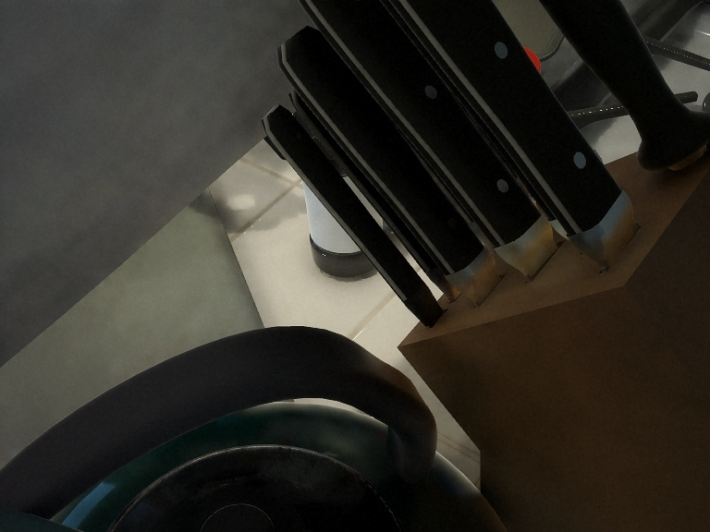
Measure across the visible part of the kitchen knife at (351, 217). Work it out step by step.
Actual size: about 1.2 cm
Opposite edges: (341, 226), (365, 207)
Size in the image = sqrt((365 - 341)^2 + (226 - 207)^2) = 31 px
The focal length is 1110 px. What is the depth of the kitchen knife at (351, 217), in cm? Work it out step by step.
Depth = focal length * actual size / size in the image = 1110 * 1.2 / 31 = 43.0 cm
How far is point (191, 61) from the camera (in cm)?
40.6
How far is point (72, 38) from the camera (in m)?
0.353
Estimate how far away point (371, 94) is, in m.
0.390
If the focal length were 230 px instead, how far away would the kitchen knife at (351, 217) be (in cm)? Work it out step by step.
Depth = focal length * actual size / size in the image = 230 * 1.2 / 31 = 8.9 cm
